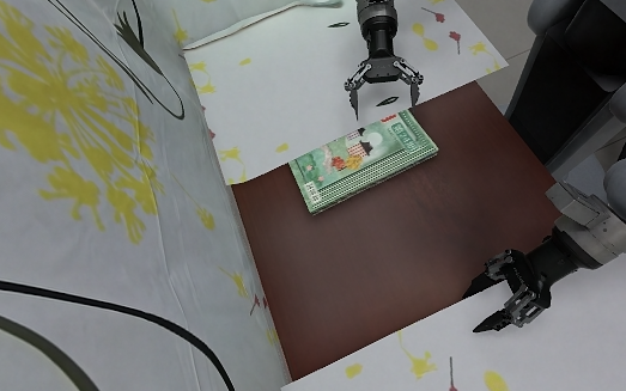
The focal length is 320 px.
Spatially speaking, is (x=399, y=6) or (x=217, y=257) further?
(x=399, y=6)

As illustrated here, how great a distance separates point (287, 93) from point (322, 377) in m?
0.543

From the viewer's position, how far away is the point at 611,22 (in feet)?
1.296

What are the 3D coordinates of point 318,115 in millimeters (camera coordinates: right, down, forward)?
(18, -173, 663)

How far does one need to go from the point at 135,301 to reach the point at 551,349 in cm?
55.3

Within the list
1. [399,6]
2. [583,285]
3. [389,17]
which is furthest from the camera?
[399,6]

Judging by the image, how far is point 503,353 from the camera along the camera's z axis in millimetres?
470

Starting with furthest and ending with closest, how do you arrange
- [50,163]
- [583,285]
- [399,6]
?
[399,6], [583,285], [50,163]

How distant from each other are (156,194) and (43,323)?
21.3cm

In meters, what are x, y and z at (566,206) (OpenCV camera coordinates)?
(0.297, 0.012, 0.340)

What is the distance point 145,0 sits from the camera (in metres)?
0.634

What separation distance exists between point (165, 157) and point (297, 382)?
1.305 ft

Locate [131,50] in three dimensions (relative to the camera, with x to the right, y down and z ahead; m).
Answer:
(-0.293, -0.240, 0.536)

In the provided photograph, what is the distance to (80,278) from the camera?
10.11 inches

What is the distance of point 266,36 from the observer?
74.6cm

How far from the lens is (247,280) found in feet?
1.823

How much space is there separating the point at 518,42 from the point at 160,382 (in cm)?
194.5

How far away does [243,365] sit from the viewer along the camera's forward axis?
42.2cm

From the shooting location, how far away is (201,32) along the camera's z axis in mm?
766

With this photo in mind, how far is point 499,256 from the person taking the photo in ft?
1.555

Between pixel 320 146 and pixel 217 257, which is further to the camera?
pixel 320 146

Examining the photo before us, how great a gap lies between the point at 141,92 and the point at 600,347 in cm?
77.4

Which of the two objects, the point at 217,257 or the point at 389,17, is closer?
the point at 217,257
